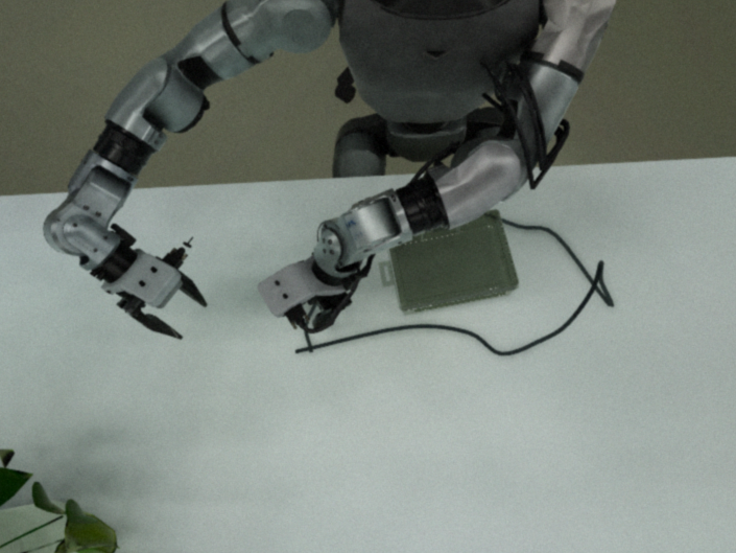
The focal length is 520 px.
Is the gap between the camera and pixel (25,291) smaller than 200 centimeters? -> Yes.
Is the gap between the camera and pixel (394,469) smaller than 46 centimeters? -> No.
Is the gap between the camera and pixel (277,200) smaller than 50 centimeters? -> No.
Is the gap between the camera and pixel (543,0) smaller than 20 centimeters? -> No.
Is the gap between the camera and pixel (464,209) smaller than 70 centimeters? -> Yes.
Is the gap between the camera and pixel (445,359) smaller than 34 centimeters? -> No.
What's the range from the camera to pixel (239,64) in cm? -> About 56.4 centimeters.
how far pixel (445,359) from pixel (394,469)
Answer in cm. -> About 16.4 centimeters.
